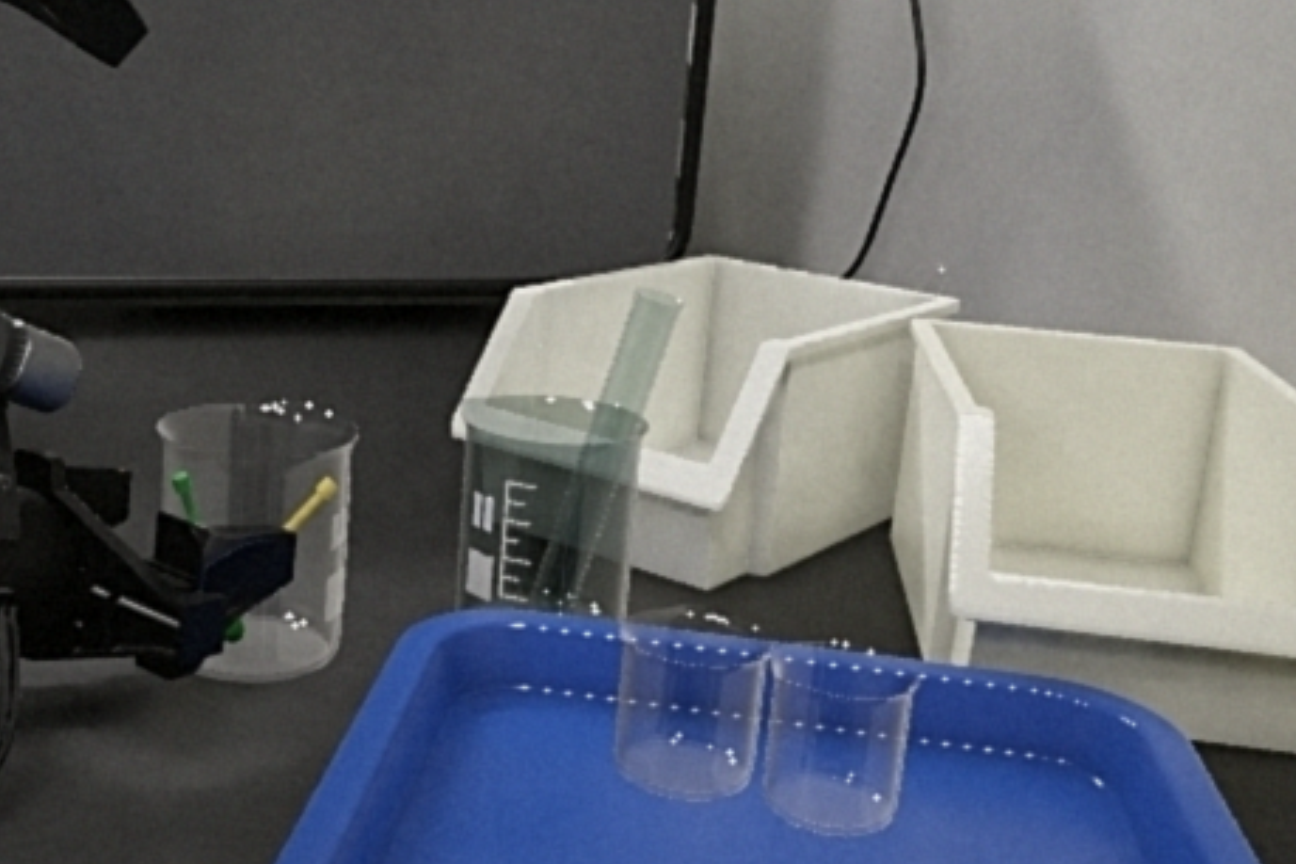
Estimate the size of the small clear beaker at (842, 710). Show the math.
True span ≈ 6.8 cm
Opposite edges: (834, 835), (847, 641)
Span in pixels = sqrt((847 - 834)^2 + (835 - 641)^2) = 194 px
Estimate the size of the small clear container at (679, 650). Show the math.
True span ≈ 7.2 cm
Opposite edges: (670, 799), (702, 607)
Span in pixels = sqrt((702 - 670)^2 + (799 - 607)^2) = 195 px
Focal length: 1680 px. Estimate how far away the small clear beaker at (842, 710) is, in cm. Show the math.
Depth = focal length * true span / span in pixels = 1680 * 6.8 / 194 = 58.9 cm
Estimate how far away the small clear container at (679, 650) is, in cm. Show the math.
Depth = focal length * true span / span in pixels = 1680 * 7.2 / 195 = 62.0 cm
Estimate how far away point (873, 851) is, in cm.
55.0
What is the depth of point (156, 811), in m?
0.55
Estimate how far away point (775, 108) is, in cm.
147.0
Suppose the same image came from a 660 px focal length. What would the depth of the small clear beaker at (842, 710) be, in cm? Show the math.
Depth = focal length * true span / span in pixels = 660 * 6.8 / 194 = 23.1 cm
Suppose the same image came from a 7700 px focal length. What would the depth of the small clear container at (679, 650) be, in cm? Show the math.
Depth = focal length * true span / span in pixels = 7700 * 7.2 / 195 = 284.3 cm
